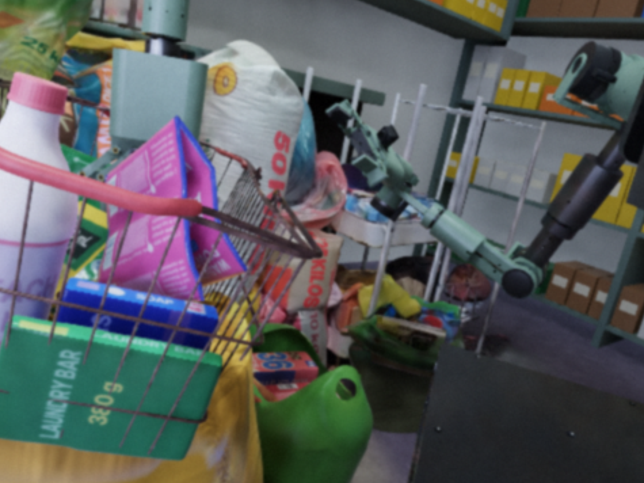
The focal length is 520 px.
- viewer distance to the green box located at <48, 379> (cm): 36
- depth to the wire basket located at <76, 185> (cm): 28
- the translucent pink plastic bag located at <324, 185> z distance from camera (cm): 137
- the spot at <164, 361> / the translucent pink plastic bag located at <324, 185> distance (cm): 104
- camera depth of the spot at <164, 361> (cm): 37
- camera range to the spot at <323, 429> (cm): 76
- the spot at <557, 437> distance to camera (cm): 65
